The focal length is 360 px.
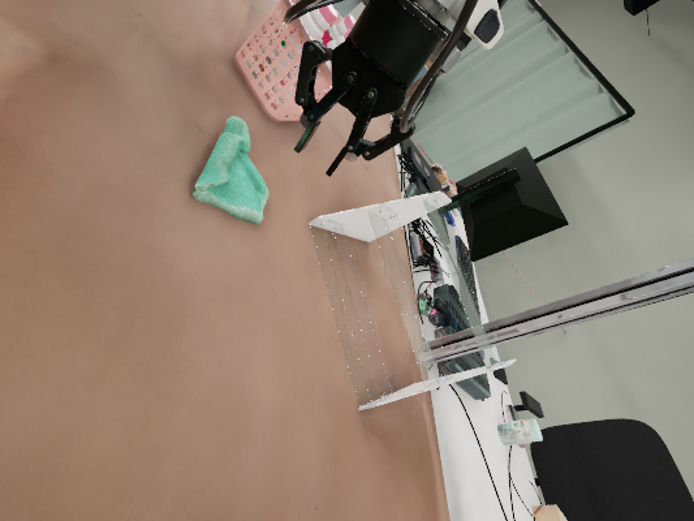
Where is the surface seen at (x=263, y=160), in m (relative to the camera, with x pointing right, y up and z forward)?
(-0.152, 0.181, 0.658)

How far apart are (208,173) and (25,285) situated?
0.246 meters

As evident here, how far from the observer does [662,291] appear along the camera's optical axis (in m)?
0.632

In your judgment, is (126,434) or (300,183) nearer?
(126,434)

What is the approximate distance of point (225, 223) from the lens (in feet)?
1.699

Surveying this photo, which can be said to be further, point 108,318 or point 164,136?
point 164,136

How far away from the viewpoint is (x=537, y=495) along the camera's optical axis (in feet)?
3.879

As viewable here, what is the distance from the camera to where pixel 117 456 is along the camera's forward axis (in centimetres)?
30.6

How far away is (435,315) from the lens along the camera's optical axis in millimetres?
1005

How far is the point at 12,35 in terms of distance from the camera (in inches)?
14.64

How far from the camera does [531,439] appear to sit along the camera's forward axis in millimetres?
1069

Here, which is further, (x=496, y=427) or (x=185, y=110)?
(x=496, y=427)

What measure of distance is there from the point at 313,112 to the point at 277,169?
322 mm

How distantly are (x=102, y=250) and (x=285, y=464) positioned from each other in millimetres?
319

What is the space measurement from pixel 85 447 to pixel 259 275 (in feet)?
0.941

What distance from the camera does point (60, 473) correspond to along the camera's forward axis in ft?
0.893

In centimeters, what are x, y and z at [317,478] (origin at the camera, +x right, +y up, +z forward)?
(-3.9, -28.3, 47.2)

